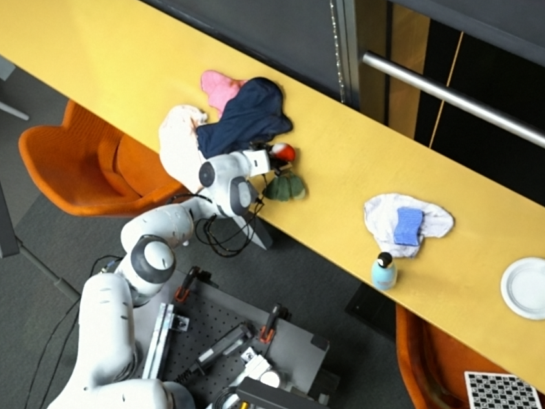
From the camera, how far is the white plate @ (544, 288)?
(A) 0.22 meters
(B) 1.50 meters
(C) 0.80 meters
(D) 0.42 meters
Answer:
(B) 1.50 meters
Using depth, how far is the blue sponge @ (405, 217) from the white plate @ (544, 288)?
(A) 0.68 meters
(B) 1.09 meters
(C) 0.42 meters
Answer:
(C) 0.42 meters
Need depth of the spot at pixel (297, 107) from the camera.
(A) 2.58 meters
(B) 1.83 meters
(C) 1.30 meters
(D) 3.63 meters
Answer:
(B) 1.83 meters
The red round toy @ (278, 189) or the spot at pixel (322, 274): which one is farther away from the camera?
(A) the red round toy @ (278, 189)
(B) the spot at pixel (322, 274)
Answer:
(B) the spot at pixel (322, 274)
